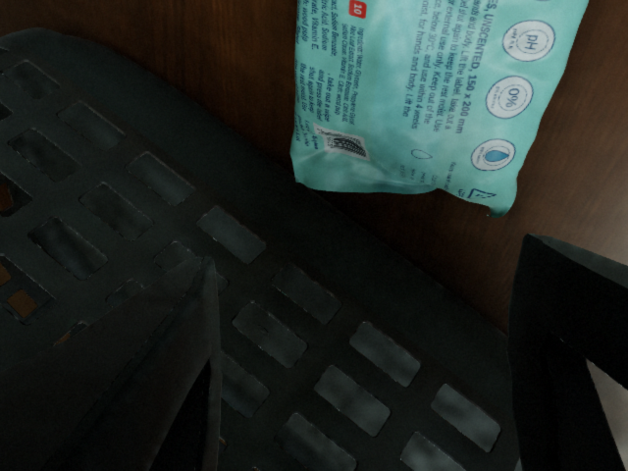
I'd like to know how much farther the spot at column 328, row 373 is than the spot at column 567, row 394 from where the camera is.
25.7 cm.
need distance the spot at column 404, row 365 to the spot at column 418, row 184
9.4 cm.
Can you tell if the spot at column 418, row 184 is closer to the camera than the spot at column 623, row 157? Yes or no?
No.
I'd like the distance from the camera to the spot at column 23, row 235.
22.1 cm.
